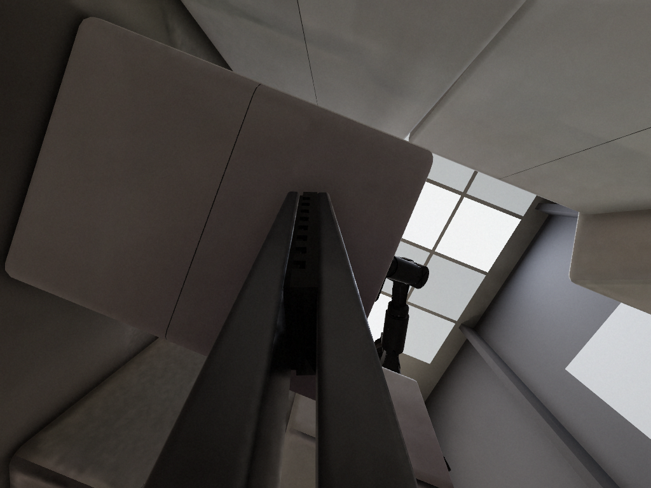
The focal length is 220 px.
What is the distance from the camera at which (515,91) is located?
97 mm

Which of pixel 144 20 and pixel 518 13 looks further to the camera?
pixel 144 20

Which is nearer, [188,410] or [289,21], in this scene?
[188,410]

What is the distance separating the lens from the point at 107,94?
8.7 cm

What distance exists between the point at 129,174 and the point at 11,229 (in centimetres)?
5.8

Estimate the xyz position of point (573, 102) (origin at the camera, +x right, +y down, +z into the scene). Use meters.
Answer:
(0.104, -0.059, 0.092)

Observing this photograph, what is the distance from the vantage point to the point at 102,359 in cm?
16.6

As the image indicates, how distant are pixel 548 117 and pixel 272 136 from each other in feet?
0.419

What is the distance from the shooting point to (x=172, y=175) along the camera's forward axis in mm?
88

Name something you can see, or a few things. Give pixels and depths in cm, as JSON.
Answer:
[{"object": "white box", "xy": [156, 135], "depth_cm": 8.7}]

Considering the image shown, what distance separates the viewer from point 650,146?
0.318 ft

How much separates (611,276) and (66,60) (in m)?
0.313

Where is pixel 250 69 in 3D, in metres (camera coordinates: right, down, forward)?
(-0.056, -0.129, 0.162)

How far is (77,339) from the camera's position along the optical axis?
140 millimetres

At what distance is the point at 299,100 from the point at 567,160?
0.152 m

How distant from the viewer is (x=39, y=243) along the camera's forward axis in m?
0.091

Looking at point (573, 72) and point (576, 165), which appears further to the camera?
point (576, 165)

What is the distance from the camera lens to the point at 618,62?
0.240 ft
